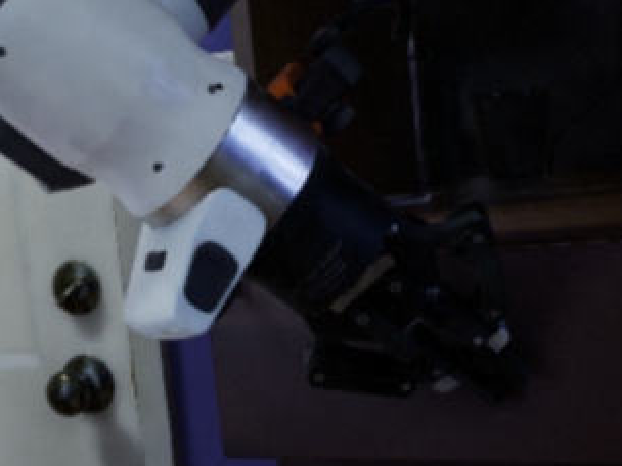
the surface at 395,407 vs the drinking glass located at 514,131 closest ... the surface at 395,407
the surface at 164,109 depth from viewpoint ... 55.7 cm
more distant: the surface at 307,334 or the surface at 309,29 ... the surface at 309,29
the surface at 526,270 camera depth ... 69.4 cm
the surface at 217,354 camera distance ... 76.9 cm
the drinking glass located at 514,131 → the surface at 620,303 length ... 43.1 cm
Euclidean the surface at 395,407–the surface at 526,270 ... 11.2 cm
